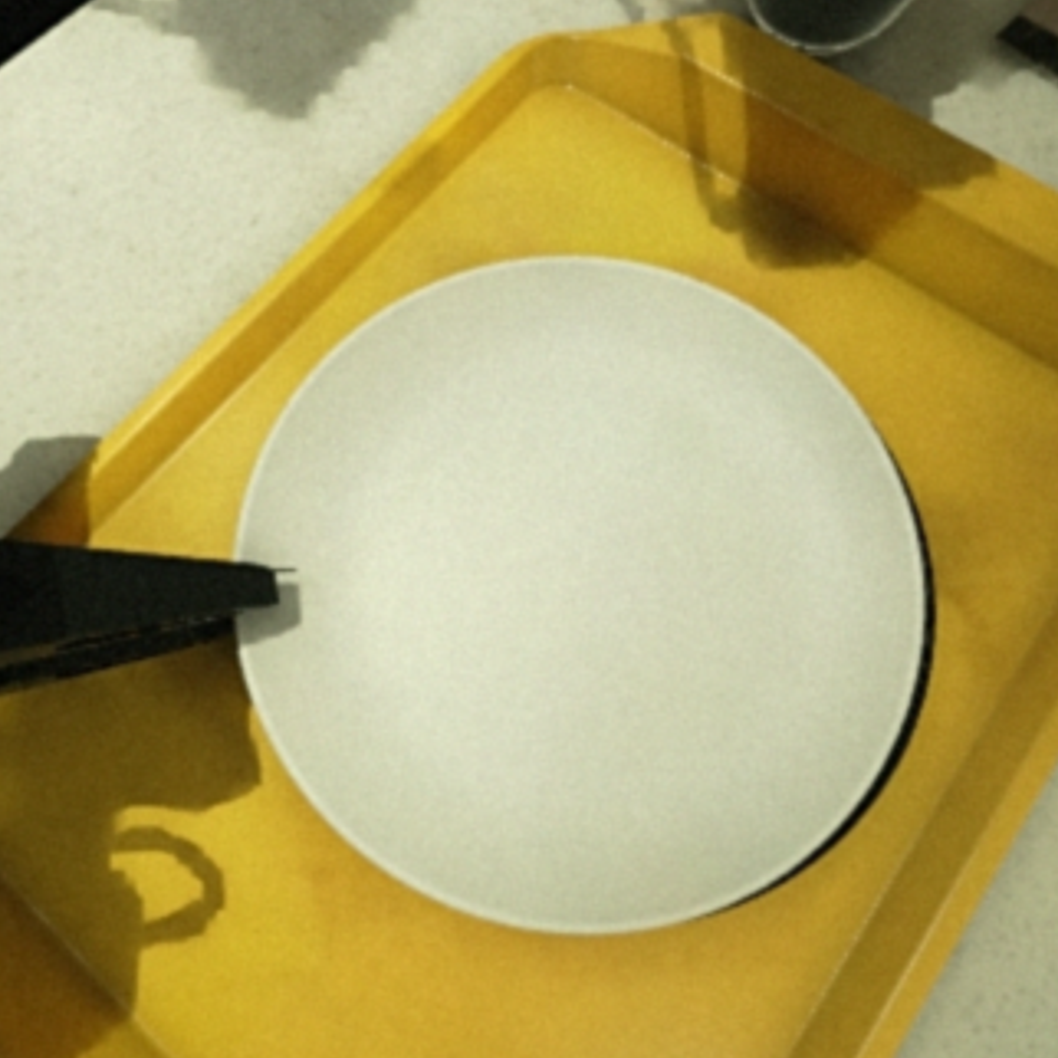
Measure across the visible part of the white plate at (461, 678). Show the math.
Physical size ≈ 20.3 cm
Edges: (578, 257), (578, 933)
Apparent size = 933 - 257 = 676 px
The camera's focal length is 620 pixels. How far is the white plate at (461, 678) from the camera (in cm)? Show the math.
Distance = focal length * physical size / apparent size = 620 * 20.3 / 676 = 18.6 cm
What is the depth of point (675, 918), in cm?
15.7
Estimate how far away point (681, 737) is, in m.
0.182
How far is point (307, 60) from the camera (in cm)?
27.3
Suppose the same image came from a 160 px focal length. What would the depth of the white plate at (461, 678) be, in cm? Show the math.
Distance = focal length * physical size / apparent size = 160 * 20.3 / 676 = 4.8 cm
